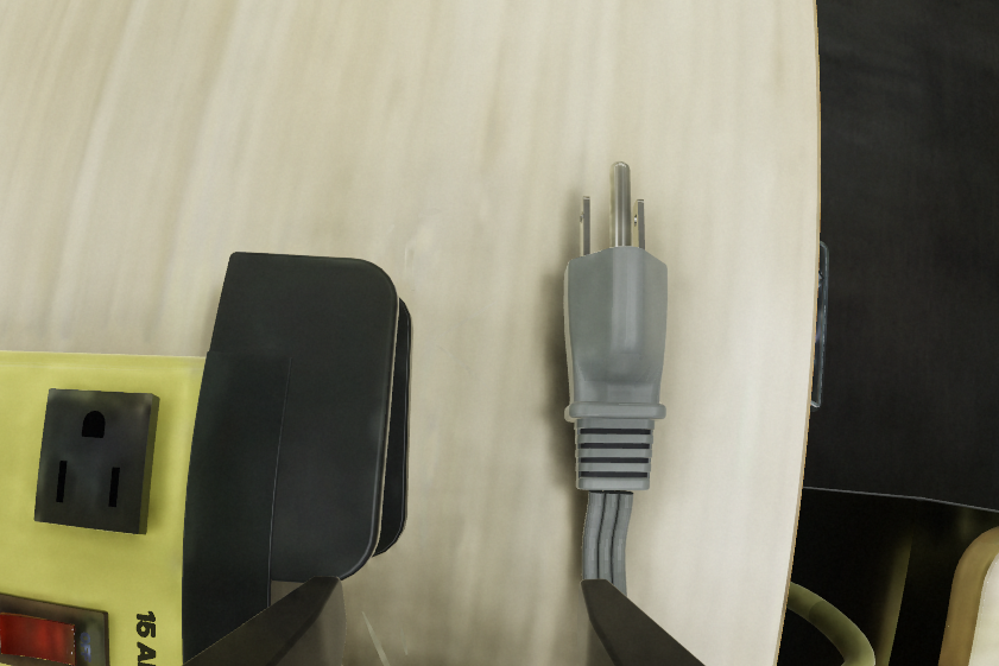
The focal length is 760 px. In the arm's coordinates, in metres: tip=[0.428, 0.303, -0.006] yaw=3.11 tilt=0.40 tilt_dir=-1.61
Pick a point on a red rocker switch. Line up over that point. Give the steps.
Red rocker switch: at (13, 630)
Going straight down, the gripper lands at: (475, 556)
Offset right in the image ≈ -0.093 m
Offset up in the image ≈ -0.014 m
Image right, in the arm's axes = (cos(yaw), sin(yaw)) = (cos(3.11), sin(3.11)) = (-1.000, 0.032)
Image up, in the arm's axes = (-sin(yaw), cos(yaw)) = (-0.032, -1.000)
Move = offset right * image right + offset up * image up = -0.093 * (-1.000, 0.032) + (-0.014) * (-0.032, -1.000) = (0.093, 0.011) m
New position = tip + move = (0.428, 0.303) + (0.093, 0.011) = (0.521, 0.314) m
Length of the move = sqrt(0.093^2 + 0.011^2) = 0.094 m
Lined up before the move (within 0.02 m)? 0.094 >= 0.02, so no
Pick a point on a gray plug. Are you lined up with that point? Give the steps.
Gray plug: at (623, 423)
Going straight down, the gripper lands at: (475, 556)
Offset right in the image ≈ 0.032 m
Offset up in the image ≈ 0.030 m
Image right, in the arm's axes = (cos(yaw), sin(yaw)) = (cos(3.11), sin(3.11)) = (-1.000, 0.032)
Image up, in the arm's axes = (-sin(yaw), cos(yaw)) = (-0.032, -1.000)
Move = offset right * image right + offset up * image up = 0.032 * (-1.000, 0.032) + 0.030 * (-0.032, -1.000) = (-0.033, -0.029) m
New position = tip + move = (0.428, 0.303) + (-0.033, -0.029) = (0.395, 0.274) m
Length of the move = sqrt((-0.033)^2 + (-0.029)^2) = 0.044 m
Lined up (within 0.02 m)? 0.044 >= 0.02, so no
